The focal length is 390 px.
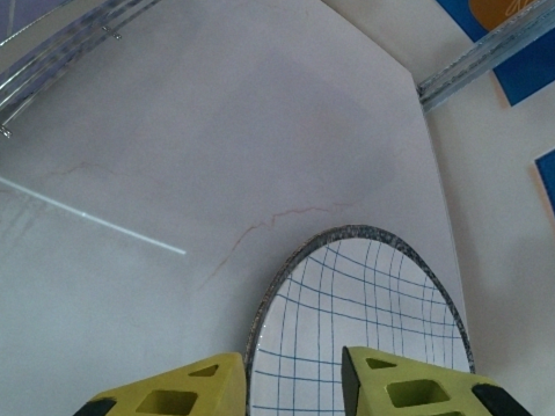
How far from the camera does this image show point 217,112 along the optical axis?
11.67 inches

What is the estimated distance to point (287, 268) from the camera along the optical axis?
0.237m

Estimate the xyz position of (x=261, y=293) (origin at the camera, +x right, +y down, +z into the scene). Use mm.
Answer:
(-11, 57, 250)

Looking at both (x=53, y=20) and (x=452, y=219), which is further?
(x=452, y=219)

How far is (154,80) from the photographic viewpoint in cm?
27.0

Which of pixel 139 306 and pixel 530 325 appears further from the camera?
pixel 530 325

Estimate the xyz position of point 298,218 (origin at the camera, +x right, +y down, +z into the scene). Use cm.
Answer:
(1.6, 0.8, 30.2)

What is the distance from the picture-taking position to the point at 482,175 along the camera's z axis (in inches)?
20.94

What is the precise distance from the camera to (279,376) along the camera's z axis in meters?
0.210

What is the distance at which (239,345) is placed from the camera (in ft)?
0.732

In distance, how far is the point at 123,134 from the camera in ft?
0.771

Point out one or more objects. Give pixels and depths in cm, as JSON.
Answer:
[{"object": "silver wire dish rack", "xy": [33, 36], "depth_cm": 9.9}]

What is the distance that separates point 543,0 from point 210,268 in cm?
65.4

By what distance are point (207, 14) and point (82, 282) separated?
0.286 m

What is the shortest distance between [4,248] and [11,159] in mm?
53

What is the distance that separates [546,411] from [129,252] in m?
0.461

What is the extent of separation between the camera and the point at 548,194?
0.427 m

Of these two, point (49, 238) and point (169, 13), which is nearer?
point (49, 238)
